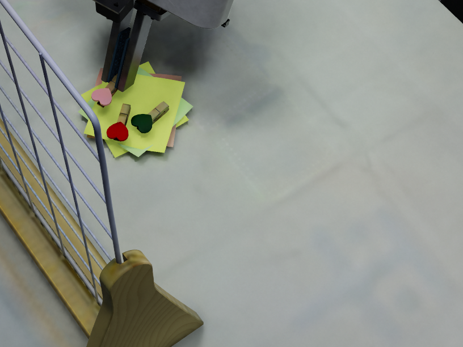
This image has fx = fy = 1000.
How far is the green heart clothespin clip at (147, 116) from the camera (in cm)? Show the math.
Actual size ≈ 3.4 cm
Endpoints: (136, 129), (161, 102)
Size in pixels = sqrt((161 - 136)^2 + (129 - 102)^2) = 37 px
Depth = focal length * actual size / size in pixels = 1000 * 3.4 / 37 = 91.9 cm
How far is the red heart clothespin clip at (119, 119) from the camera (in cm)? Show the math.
Actual size ≈ 3.6 cm
Endpoints: (115, 140), (124, 103)
Size in pixels = sqrt((124 - 115)^2 + (140 - 103)^2) = 38 px
Depth = focal length * actual size / size in pixels = 1000 * 3.6 / 38 = 94.7 cm
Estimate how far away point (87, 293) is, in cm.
82.6
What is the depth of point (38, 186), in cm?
86.8
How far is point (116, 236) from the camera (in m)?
0.612
